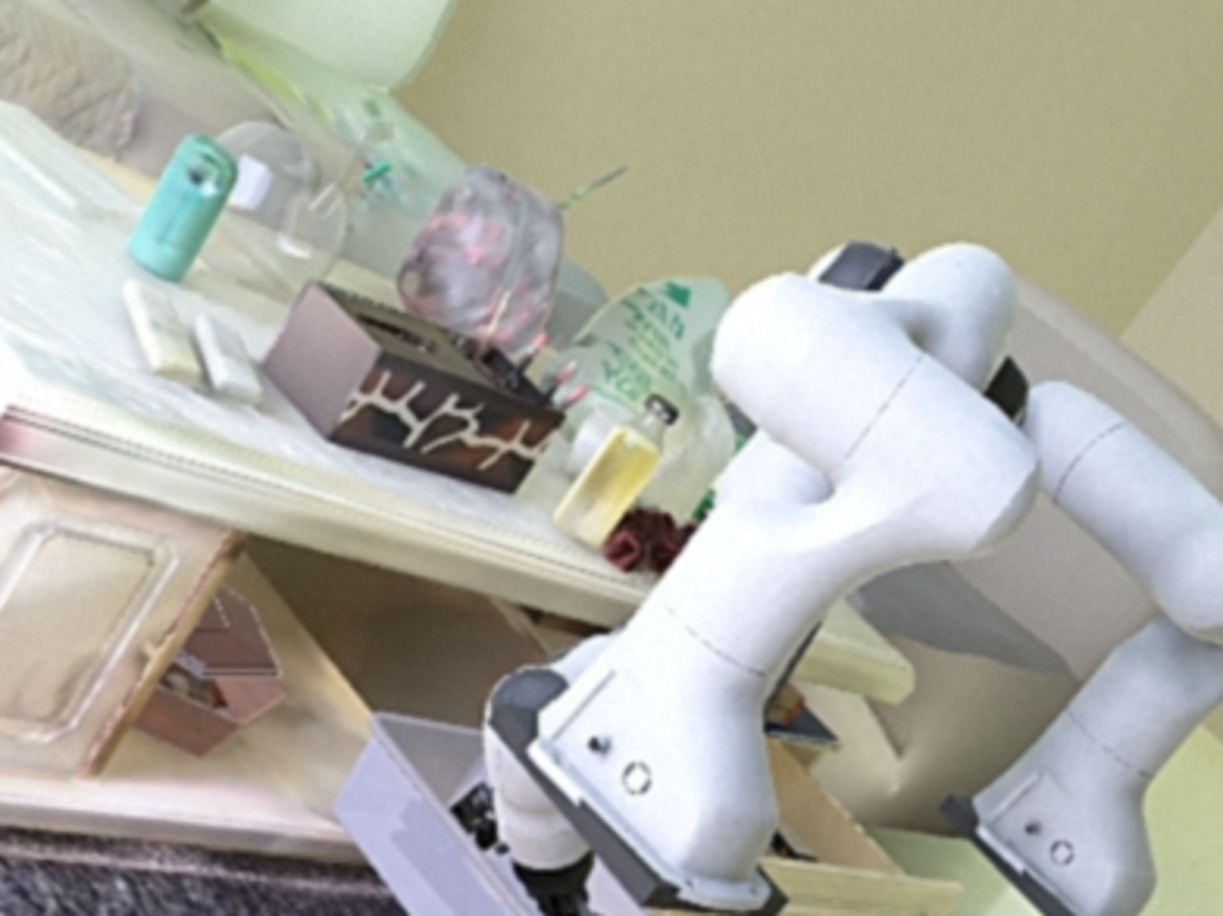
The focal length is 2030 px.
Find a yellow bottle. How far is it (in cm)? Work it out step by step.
Pixel: (586, 514)
Endpoints: (571, 537), (656, 418)
Size in pixels = sqrt((656 - 571)^2 + (537 - 418)^2) = 146 px
Actual size: about 14.7 cm
Depth = focal length * actual size / size in pixels = 2030 * 14.7 / 146 = 204.4 cm
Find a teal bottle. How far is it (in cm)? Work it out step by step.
Pixel: (170, 220)
Endpoints: (149, 271), (209, 162)
Size in pixels = sqrt((209 - 149)^2 + (271 - 162)^2) = 124 px
Actual size: about 11.9 cm
Depth = focal length * actual size / size in pixels = 2030 * 11.9 / 124 = 194.8 cm
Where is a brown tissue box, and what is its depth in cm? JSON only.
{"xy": [395, 414], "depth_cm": 186.1}
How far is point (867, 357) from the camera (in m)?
1.38
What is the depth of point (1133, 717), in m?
1.97
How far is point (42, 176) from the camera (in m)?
1.95
